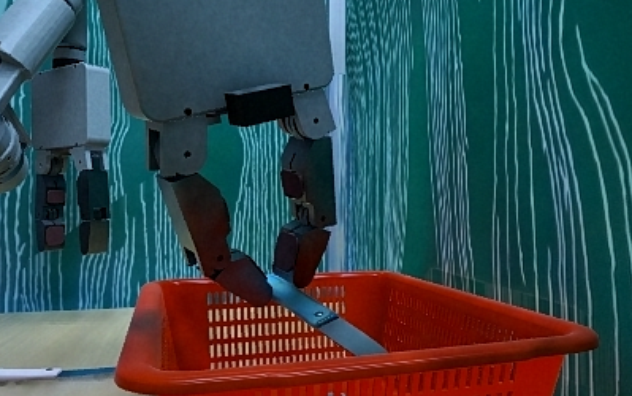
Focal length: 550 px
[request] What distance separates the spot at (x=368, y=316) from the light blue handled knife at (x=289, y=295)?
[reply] 192 millimeters
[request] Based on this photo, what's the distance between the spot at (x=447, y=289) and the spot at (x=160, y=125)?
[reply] 278 millimeters
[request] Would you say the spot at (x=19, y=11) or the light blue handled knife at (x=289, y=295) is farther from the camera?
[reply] the spot at (x=19, y=11)
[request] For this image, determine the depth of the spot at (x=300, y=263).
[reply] 451 millimeters
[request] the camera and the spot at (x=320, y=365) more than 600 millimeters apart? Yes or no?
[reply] no
